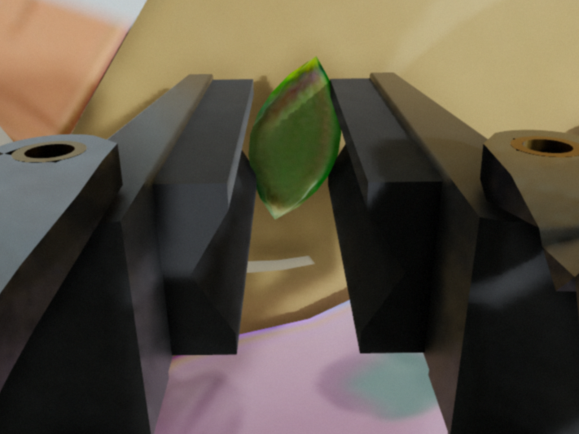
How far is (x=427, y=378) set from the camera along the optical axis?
0.16 m

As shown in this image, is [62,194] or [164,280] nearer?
[62,194]

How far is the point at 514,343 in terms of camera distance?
52mm

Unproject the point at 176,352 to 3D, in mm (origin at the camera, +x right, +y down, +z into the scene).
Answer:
(-13, 16, 68)

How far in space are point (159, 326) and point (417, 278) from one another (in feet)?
0.09

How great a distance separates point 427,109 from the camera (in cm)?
8.4

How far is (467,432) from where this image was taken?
56mm

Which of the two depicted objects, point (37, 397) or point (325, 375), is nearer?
point (37, 397)

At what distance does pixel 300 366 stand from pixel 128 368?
11.2cm

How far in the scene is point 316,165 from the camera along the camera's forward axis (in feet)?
0.38

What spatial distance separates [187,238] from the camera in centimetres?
6.2

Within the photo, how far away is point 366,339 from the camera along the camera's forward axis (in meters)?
0.07

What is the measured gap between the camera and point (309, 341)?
0.16 meters

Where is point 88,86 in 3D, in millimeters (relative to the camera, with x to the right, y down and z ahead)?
(-46, -29, 134)

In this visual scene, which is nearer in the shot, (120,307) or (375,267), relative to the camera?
(120,307)

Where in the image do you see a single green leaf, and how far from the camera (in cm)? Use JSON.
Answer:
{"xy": [306, 122], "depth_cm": 11.1}

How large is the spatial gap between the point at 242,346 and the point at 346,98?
8.5 centimetres

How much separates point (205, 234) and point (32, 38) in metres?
0.09
